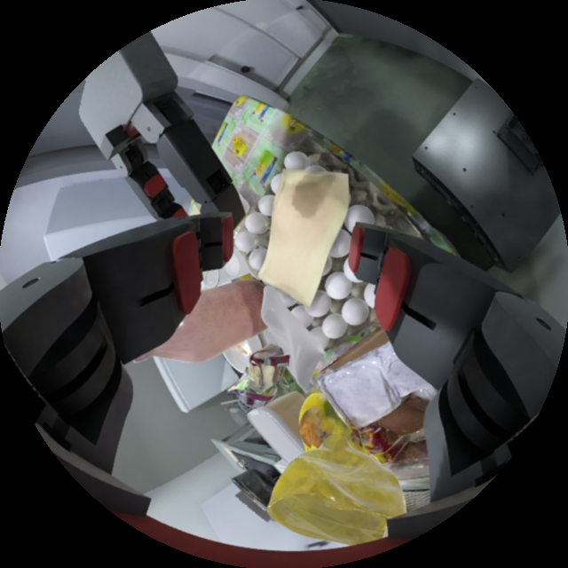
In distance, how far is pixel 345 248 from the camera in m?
0.27

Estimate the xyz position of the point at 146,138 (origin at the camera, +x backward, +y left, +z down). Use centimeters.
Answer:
(-12.6, 13.9, -14.8)

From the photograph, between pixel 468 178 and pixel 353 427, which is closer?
pixel 353 427

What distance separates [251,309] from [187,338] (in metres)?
0.14

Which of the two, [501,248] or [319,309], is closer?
[319,309]

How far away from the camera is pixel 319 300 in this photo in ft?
1.02

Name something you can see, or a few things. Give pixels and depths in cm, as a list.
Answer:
- pale yellow dough sheet (309, 206): 26.4 cm
- egg (258, 224): 36.2 cm
- translucent grey wavy sheet (303, 359): 31.3 cm

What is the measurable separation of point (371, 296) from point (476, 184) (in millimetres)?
589

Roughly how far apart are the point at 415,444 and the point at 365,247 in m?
0.42

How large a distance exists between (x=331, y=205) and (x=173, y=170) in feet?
0.65

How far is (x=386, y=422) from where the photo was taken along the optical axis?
0.26 metres

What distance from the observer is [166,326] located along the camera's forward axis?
0.216 feet

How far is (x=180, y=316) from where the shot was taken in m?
0.07

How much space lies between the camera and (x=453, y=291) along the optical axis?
0.04m

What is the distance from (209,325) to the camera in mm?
305

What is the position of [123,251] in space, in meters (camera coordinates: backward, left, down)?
(-0.046, 0.049, -0.010)

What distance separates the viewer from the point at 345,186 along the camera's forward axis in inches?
8.90
